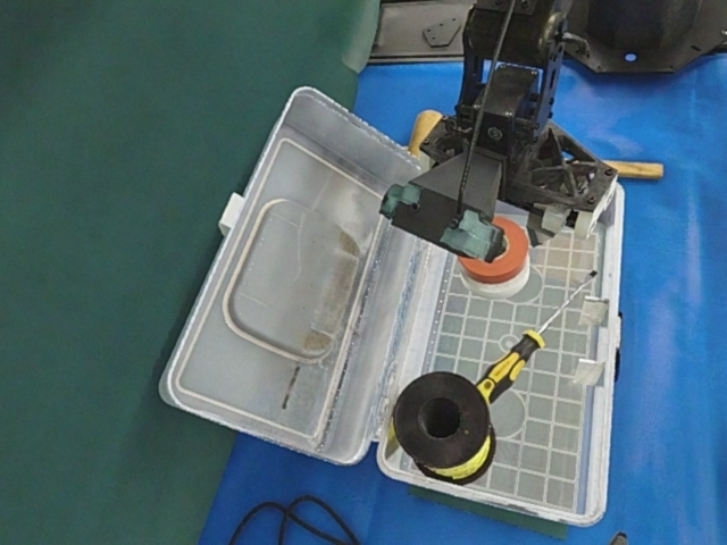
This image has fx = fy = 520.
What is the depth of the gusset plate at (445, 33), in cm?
79.4
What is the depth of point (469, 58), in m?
0.339
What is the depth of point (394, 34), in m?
0.829
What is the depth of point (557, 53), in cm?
31.7
